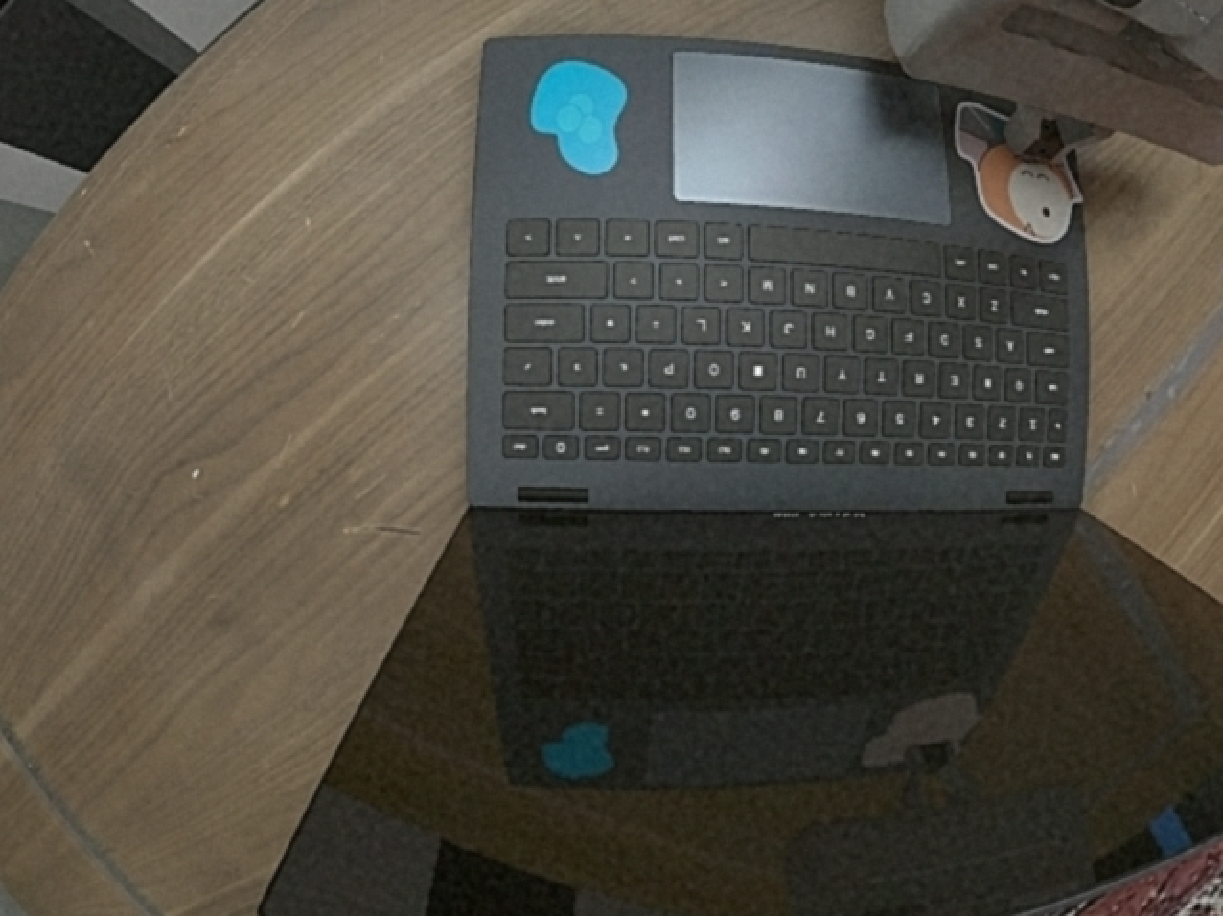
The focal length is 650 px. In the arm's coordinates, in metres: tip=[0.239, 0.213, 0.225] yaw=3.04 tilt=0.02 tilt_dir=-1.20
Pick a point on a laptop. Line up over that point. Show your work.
Laptop: pixel (687, 351)
Where the gripper would land: (630, 626)
Gap right in the image ≈ 0.022 m
Gap up in the image ≈ 0.122 m
Image right, in the arm's axes = (cos(yaw), sin(yaw)) = (cos(3.04), sin(3.04)) = (-0.995, 0.101)
Image up, in the arm's axes = (-sin(yaw), cos(yaw)) = (-0.101, -0.995)
Move = gap right × image right + gap up × image up = 0.022 × (-0.995, 0.101) + 0.122 × (-0.101, -0.995) = (-0.034, -0.119) m
Target = tip + move = (0.239, 0.213) + (-0.034, -0.119) = (0.205, 0.094) m
Distance to move = √((-0.034)² + (-0.119)²) = 0.124 m
Lined up to begin with (within 0.02 m)? 0.124 ≥ 0.02, so no
